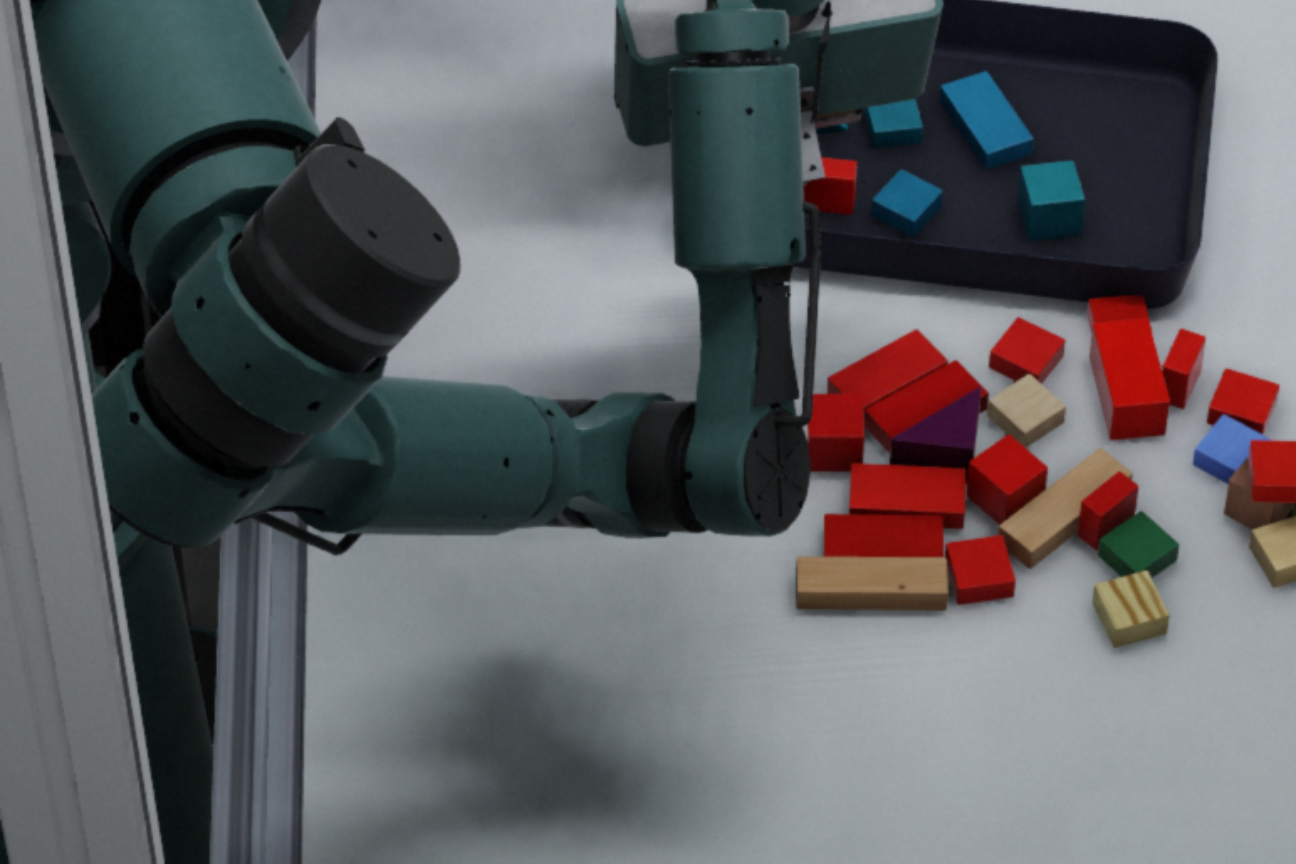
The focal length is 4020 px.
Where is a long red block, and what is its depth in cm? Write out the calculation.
Position in the image: (1135, 398)
Endpoints: (1114, 320), (1144, 437)
Span in the image = sqrt((1144 - 1114)**2 + (437 - 320)**2) = 121 px
Physical span ~ 6.4 cm
Depth = focal length * physical span / span in the image = 4020 * 6.4 / 121 = 212.6 cm
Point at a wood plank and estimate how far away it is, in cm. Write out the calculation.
Position in the image: (924, 574)
Endpoints: (795, 583), (948, 583)
Span in the image = 948 - 795 = 153 px
Physical span ~ 7.6 cm
Depth = focal length * physical span / span in the image = 4020 * 7.6 / 153 = 199.7 cm
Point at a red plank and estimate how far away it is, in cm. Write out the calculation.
Position in the image: (919, 485)
Endpoints: (849, 492), (964, 499)
Span in the image = sqrt((964 - 849)**2 + (499 - 492)**2) = 115 px
Physical span ~ 5.9 cm
Depth = focal length * physical span / span in the image = 4020 * 5.9 / 115 = 206.2 cm
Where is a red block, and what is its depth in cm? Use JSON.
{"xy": [1293, 484], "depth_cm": 201.8}
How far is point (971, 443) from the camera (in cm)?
204.8
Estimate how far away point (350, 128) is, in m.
1.562
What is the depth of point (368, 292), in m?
1.502
